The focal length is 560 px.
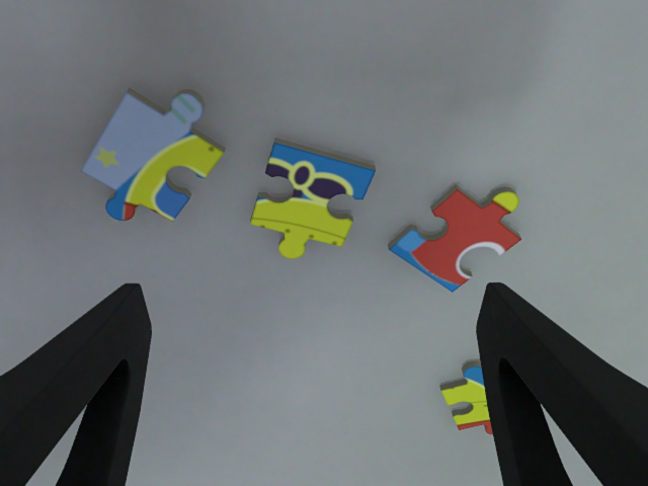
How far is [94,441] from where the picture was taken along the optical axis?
0.320 feet

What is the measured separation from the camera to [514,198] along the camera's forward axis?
161 mm

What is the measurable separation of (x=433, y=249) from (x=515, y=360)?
0.078 m

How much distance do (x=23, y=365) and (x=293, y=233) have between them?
3.81 inches

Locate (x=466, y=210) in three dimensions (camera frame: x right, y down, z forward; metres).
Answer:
(0.041, -0.010, 0.163)

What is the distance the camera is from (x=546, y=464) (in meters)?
0.097

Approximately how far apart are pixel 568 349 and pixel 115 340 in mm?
74

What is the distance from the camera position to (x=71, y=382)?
81 millimetres

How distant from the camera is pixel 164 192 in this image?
6.22 inches

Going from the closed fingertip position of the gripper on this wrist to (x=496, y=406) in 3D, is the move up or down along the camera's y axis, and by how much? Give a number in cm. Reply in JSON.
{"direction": "down", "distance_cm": 1.8}

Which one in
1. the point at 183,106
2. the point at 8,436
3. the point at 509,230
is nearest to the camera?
the point at 8,436

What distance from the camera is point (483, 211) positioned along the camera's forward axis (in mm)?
163

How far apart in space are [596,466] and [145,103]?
12.4 centimetres

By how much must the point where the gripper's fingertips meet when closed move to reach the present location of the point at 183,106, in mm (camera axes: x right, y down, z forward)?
(-34, -47, 27)

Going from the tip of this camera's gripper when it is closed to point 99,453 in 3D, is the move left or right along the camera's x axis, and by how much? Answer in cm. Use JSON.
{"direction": "left", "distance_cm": 3.7}

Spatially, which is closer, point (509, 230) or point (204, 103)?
point (204, 103)

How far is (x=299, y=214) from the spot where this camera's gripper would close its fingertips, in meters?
0.053

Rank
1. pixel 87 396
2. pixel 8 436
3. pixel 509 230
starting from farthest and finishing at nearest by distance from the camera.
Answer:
pixel 509 230 → pixel 87 396 → pixel 8 436

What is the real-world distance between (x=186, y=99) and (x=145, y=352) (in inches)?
2.54

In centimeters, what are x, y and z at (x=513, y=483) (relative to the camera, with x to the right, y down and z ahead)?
(3.4, 4.3, 9.9)

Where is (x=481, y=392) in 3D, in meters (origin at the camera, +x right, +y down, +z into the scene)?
(0.061, 0.058, 0.217)

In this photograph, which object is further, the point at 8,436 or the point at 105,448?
the point at 105,448

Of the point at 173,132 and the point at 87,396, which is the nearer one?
the point at 87,396

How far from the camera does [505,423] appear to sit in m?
0.101

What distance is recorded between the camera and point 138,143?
0.148m

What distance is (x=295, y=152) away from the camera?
0.494 feet
